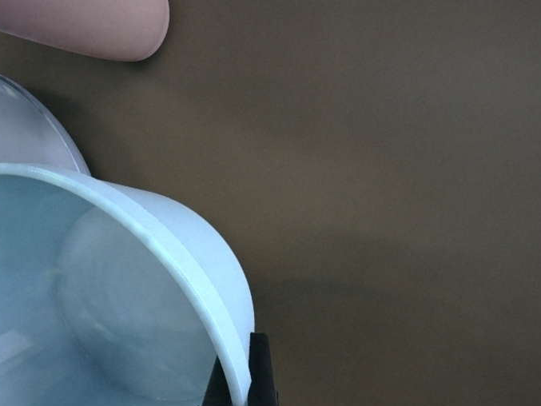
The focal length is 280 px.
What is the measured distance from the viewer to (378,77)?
0.154 meters

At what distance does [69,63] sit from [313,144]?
0.185m

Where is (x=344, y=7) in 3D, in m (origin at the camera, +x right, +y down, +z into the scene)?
(0.039, -0.103, 0.153)

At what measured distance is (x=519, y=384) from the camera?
0.161 metres

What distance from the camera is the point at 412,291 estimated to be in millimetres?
167

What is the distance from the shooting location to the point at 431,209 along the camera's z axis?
158 mm

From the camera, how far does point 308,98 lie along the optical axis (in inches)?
6.44

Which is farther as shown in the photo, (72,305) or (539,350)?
(539,350)

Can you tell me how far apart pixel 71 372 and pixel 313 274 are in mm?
135

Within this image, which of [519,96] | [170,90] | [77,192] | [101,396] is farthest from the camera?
[170,90]

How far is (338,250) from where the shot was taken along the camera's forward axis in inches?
6.80

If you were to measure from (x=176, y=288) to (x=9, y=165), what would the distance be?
0.071 meters

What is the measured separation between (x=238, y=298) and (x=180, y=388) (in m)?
0.073

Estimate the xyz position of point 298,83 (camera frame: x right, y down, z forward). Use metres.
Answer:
(0.016, -0.069, 0.163)

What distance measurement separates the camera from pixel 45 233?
109mm

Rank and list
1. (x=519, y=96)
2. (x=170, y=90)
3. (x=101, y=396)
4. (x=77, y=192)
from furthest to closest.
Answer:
(x=170, y=90) > (x=519, y=96) > (x=101, y=396) > (x=77, y=192)

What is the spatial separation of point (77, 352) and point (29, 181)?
0.305 feet

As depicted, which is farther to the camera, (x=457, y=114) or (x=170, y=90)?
(x=170, y=90)

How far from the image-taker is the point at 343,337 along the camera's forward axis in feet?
0.593

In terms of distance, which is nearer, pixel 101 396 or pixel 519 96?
pixel 101 396

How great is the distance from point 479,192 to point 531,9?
0.279 ft

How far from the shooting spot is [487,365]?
16.4 centimetres

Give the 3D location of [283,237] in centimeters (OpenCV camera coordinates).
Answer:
(0.8, 2.3, 18.0)
